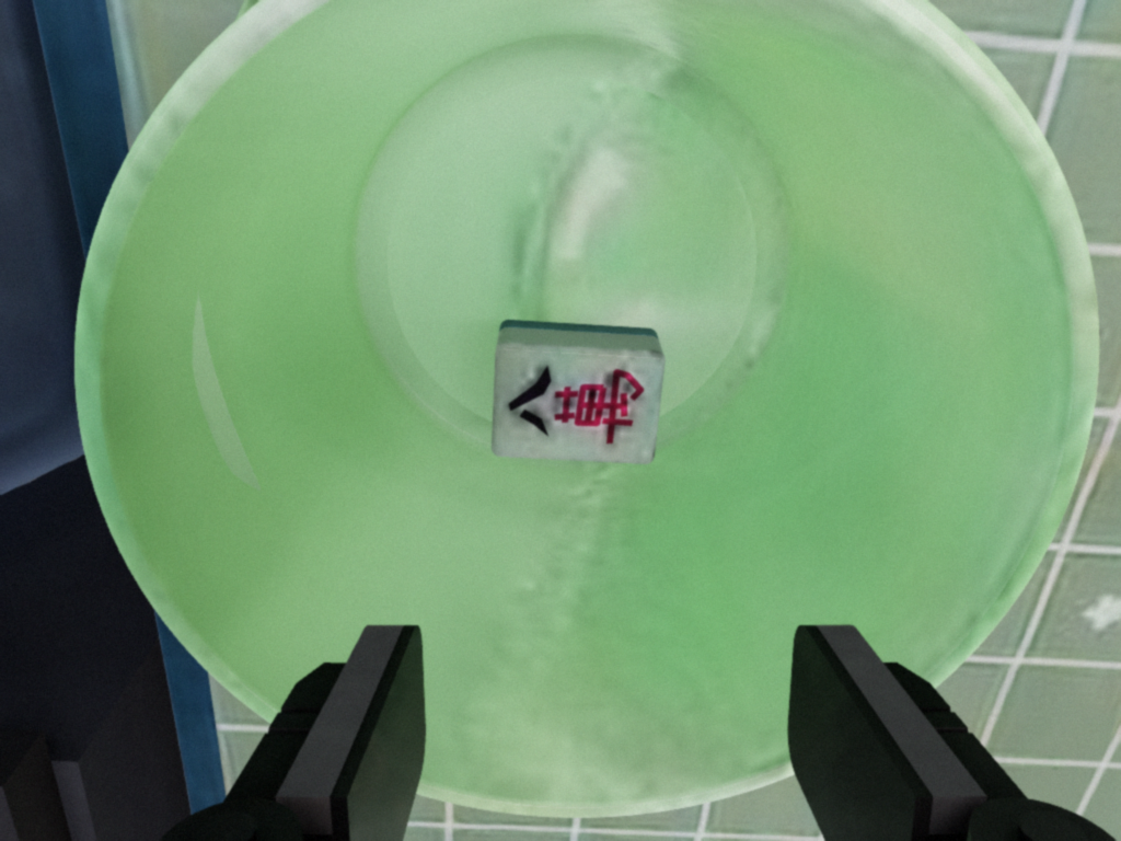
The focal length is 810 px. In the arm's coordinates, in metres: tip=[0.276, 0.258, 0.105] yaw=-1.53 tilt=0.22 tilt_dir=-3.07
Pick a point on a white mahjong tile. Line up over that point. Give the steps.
White mahjong tile: at (568, 377)
Where the gripper would land: (582, 380)
Error right in the picture ≈ -0.003 m
Error up in the picture ≈ 0.001 m
Picture right, in the arm's axes = (cos(yaw), sin(yaw)) = (cos(-1.53), sin(-1.53)) = (0.041, -0.999)
Picture up, in the arm's axes = (-sin(yaw), cos(yaw)) = (0.999, 0.041)
Move = error right * picture right + error up * picture up = -0.003 * (0.041, -0.999) + 0.001 * (0.999, 0.041) = (0.001, 0.003) m
New position = tip + move = (0.276, 0.258) + (0.001, 0.003) = (0.277, 0.261) m
Distance to move = sqrt(0.001^2 + 0.003^2) = 0.003 m
Lined up before the move (within 0.02 m)? 0.003 < 0.02, so yes
